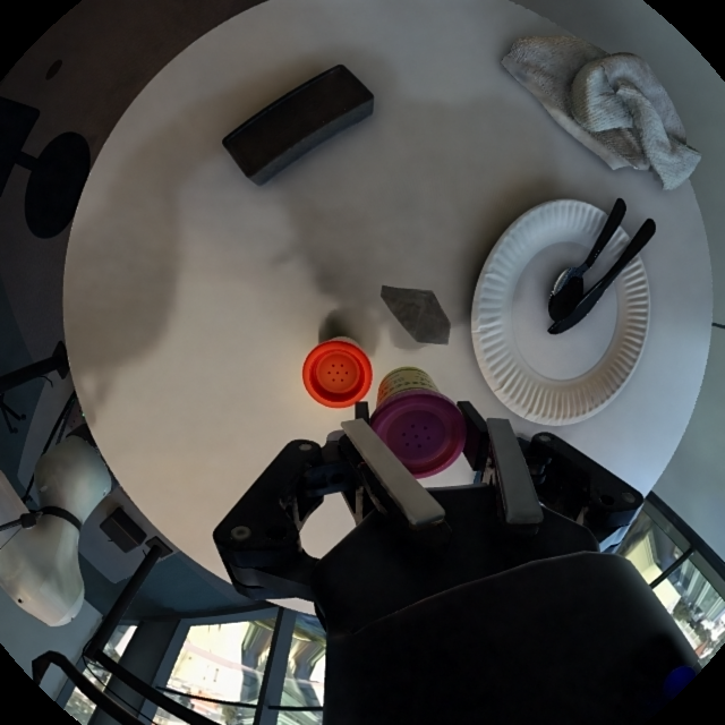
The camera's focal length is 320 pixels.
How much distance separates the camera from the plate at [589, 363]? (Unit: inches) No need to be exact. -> approx. 11 inches
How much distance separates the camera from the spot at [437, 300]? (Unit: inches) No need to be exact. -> approx. 10 inches
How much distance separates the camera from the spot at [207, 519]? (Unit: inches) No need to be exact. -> approx. 13 inches
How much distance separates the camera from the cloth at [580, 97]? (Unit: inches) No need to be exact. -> approx. 7 inches
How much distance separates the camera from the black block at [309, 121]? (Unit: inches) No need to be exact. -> approx. 8 inches
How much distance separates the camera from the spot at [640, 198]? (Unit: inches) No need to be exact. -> approx. 9 inches
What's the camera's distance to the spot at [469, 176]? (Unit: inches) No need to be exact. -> approx. 9 inches
